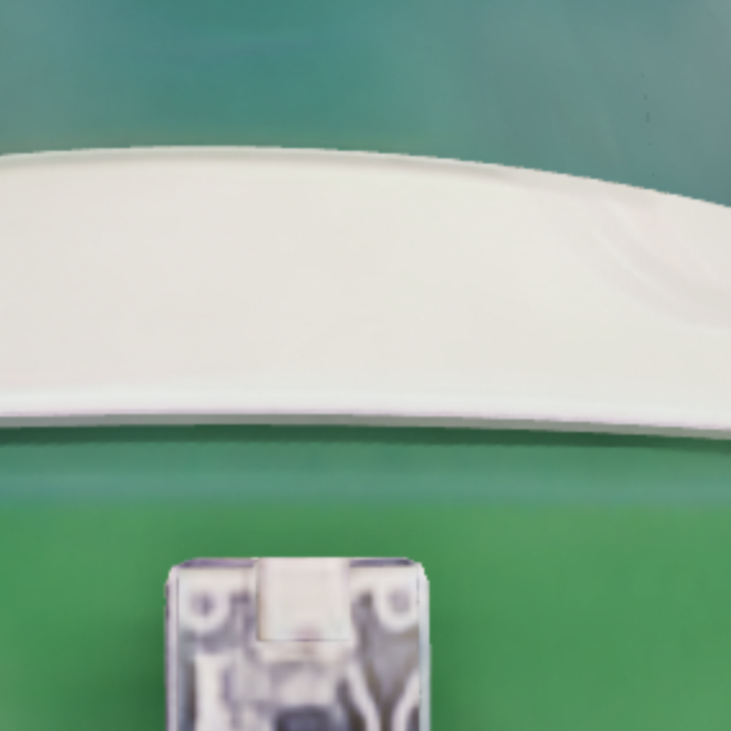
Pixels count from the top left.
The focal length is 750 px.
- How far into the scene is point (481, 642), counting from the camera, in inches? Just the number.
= 4.4
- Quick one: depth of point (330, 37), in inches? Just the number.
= 4.9
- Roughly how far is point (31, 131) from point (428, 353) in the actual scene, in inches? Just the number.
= 2.8
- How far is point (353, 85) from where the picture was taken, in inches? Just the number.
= 4.8
